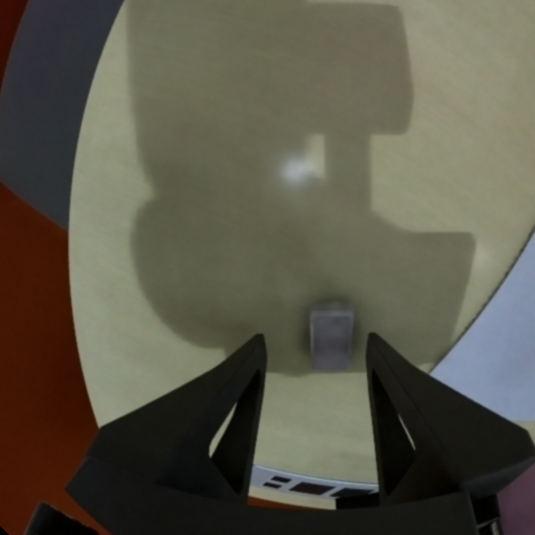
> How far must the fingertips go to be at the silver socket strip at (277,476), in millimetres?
184 mm
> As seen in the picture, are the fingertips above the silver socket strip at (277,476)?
yes
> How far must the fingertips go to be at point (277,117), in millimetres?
87 mm
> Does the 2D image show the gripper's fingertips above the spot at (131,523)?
yes
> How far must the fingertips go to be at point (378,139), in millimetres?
82 mm
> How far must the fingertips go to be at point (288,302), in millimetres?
21 mm
